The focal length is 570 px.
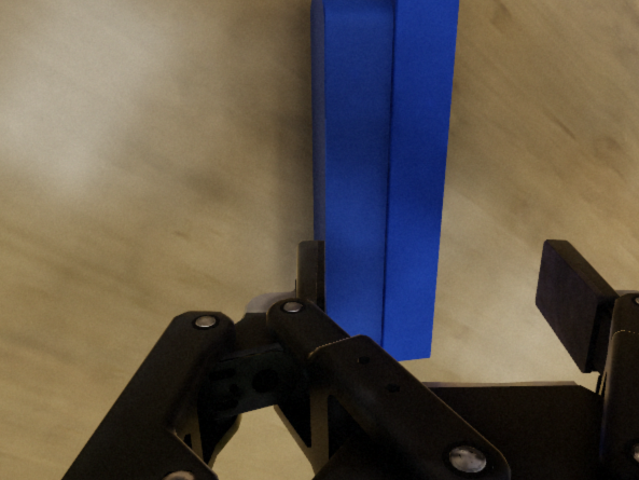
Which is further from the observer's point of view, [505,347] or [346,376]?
[505,347]

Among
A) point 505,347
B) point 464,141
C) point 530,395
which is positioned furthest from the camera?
point 505,347

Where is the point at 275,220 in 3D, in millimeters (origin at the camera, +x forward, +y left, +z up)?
(209, 16, 7)

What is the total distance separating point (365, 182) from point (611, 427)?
11.5 centimetres

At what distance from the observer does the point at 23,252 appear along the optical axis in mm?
185

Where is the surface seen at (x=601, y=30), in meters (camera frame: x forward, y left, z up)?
(0.225, -0.113, 0.084)

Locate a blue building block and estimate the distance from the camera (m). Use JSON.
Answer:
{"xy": [378, 150], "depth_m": 0.180}

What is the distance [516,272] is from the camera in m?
0.26

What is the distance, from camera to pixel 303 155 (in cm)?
20.3

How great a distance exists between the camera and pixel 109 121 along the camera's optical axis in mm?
179

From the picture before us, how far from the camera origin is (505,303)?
10.27 inches

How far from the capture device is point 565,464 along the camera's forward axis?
0.08 m

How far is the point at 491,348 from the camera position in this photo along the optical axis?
269mm

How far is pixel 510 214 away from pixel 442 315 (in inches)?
2.10

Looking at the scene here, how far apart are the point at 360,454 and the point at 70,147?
0.14 m

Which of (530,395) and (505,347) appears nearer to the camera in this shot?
(530,395)

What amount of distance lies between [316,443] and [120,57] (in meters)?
0.13

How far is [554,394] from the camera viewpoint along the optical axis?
0.10 m
